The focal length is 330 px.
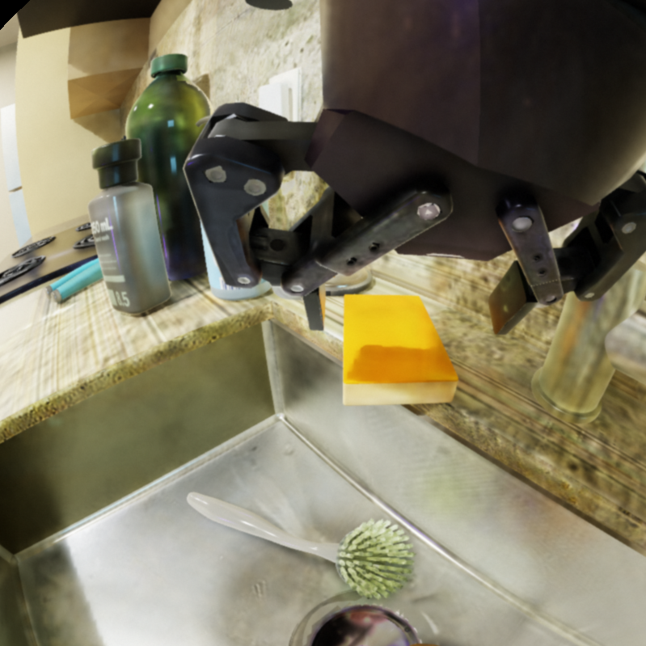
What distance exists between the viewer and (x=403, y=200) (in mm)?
72

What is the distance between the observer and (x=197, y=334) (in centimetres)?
27.4

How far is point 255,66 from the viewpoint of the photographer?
0.396 meters

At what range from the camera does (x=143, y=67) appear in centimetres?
85.3

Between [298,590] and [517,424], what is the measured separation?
0.716 ft

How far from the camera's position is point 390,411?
22.4 centimetres

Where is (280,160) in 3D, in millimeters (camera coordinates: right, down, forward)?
(-11, -40, 74)

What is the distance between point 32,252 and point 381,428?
1.067 meters

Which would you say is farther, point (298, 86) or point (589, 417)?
point (298, 86)

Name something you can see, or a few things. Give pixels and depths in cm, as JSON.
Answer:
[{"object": "green scrub brush", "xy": [360, 549], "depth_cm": 22.7}, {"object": "small grey bottle", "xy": [139, 246], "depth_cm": 27.5}]

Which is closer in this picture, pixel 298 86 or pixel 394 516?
pixel 394 516

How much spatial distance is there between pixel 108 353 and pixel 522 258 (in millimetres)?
295

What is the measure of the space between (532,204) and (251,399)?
0.331 meters

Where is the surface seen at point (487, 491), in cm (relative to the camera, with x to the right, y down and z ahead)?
(10.5, 10.7, 17.2)

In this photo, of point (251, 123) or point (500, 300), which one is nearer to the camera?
point (251, 123)

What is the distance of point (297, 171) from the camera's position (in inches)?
16.09

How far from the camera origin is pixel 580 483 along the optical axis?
0.122 metres

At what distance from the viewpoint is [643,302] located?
0.122 m
